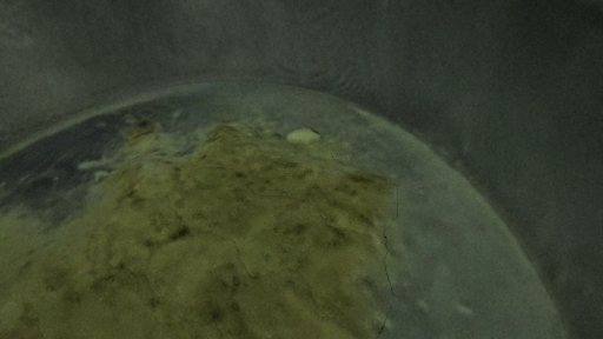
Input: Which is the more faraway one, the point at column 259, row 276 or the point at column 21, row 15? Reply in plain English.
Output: The point at column 21, row 15 is further.
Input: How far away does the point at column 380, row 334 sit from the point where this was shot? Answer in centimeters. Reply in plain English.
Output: 8 cm, roughly.
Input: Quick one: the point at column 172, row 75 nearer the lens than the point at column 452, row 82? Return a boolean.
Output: False
